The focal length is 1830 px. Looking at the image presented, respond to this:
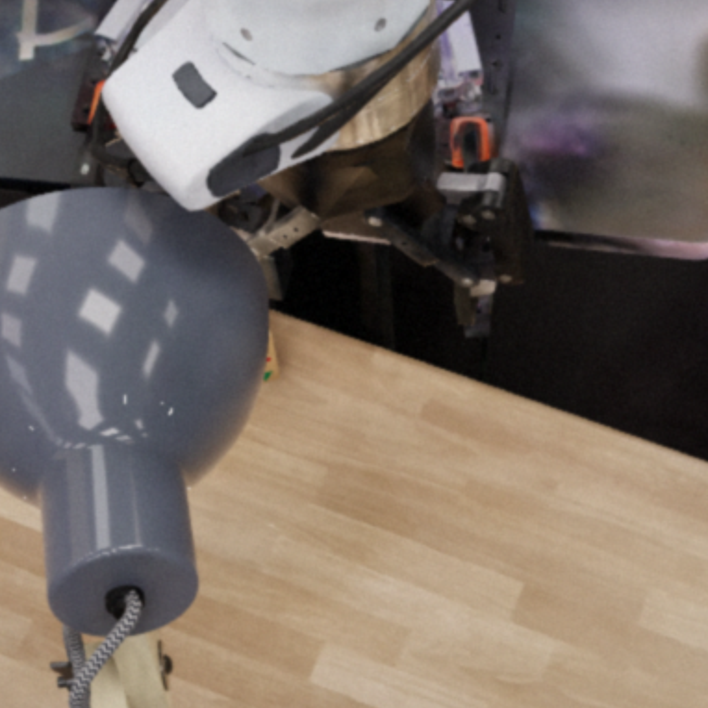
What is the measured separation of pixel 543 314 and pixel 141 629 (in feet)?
4.599

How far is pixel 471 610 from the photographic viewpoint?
111.3 centimetres

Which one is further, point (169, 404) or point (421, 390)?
point (421, 390)

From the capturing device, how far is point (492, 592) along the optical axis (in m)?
1.119

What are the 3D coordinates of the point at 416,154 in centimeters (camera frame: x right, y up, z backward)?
(2.5, 8.1, -74.9)

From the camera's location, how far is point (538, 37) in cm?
133.2

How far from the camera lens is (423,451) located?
1171mm

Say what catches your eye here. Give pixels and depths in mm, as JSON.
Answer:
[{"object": "desk lamp", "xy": [106, 349], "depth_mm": 716}]

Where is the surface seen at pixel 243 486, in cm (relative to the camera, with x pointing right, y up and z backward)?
(-7.0, -8.4, -116.5)

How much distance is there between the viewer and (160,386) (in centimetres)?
72.3

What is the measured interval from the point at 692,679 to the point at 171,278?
498 millimetres

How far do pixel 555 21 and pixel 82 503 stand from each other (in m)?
0.752

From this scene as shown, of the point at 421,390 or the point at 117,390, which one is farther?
the point at 421,390

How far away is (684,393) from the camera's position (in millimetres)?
2015

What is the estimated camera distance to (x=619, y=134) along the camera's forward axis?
1.285 metres

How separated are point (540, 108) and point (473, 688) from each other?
0.434 meters

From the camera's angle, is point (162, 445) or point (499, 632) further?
point (499, 632)

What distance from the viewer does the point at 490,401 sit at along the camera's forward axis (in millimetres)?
1187
